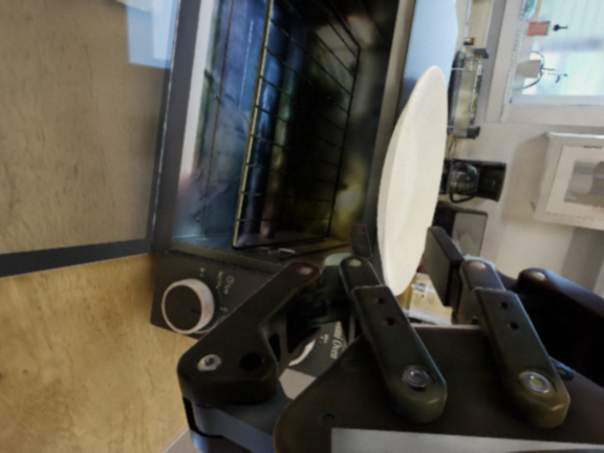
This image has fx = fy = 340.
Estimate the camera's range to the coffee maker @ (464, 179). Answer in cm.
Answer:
163 centimeters
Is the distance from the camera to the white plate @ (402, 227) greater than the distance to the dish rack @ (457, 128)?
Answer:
no
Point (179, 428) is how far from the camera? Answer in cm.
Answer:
41 centimeters
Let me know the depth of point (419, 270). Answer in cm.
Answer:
159 centimeters
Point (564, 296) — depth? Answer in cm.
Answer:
10 centimeters
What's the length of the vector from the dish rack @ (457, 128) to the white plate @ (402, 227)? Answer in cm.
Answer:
146 centimeters
